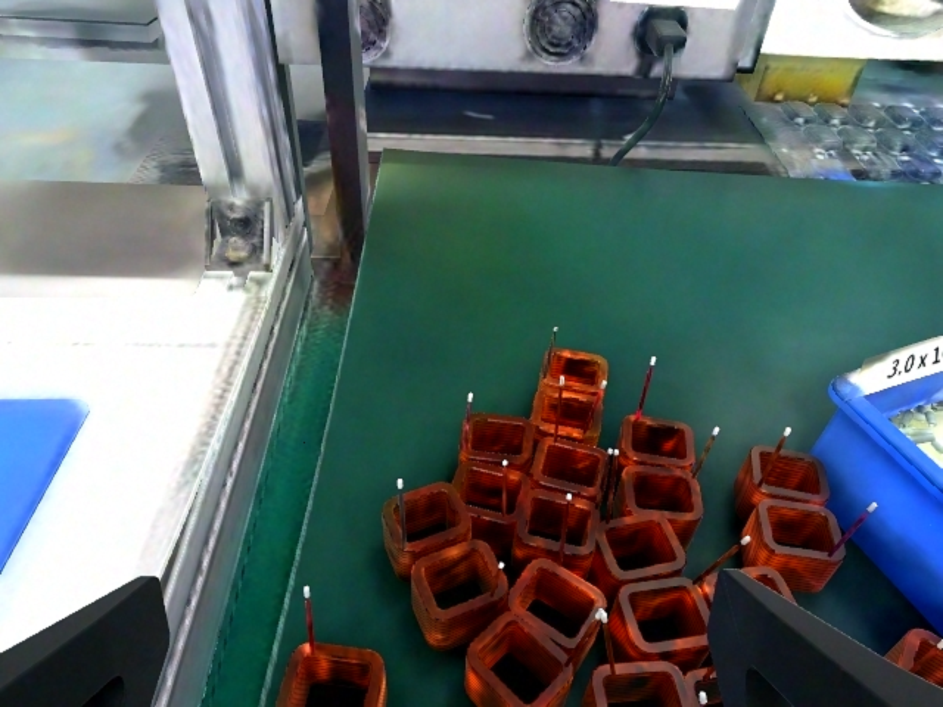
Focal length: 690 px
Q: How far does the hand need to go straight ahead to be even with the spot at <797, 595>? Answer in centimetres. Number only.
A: 11.6
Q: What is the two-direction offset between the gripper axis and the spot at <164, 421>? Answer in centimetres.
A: 12.7 to the left; 6.3 down
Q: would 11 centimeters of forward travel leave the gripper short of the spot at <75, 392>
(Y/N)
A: Y.
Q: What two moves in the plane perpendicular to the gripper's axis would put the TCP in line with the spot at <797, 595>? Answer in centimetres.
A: 13.0 to the right; 10.6 down
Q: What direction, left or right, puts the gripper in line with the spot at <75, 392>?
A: left
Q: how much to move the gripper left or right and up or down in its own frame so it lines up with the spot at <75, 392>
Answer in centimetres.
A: 17.2 to the left; 5.7 down
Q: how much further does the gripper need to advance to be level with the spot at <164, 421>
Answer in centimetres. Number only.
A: 17.8
